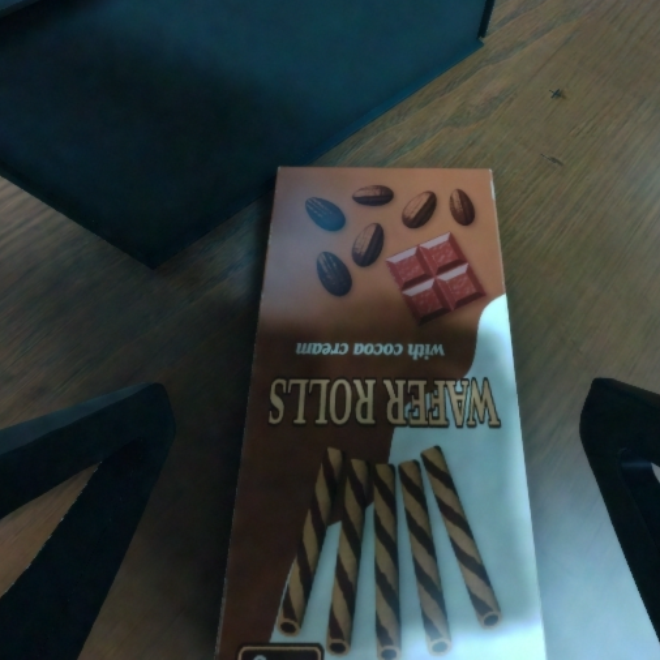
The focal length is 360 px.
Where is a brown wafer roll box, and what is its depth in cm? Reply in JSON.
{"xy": [408, 534], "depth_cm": 8.7}
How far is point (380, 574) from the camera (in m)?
0.085
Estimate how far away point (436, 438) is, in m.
0.095
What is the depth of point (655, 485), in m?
0.063
